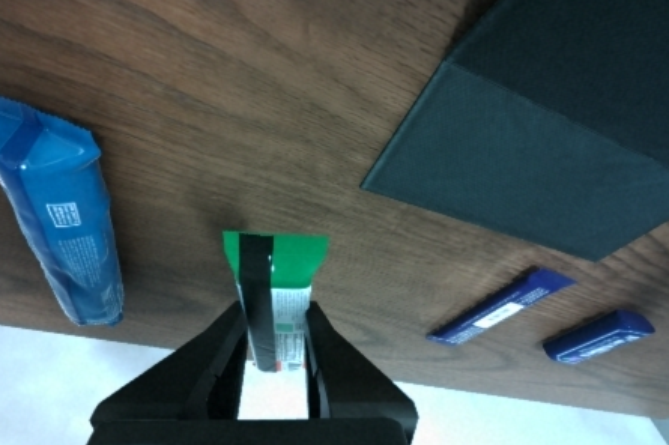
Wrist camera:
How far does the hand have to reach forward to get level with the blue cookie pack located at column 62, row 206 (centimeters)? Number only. 2.1
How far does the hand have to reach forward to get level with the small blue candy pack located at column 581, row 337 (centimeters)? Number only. 11.1
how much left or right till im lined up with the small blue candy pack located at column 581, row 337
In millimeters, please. 288 right
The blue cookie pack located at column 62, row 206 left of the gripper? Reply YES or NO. YES
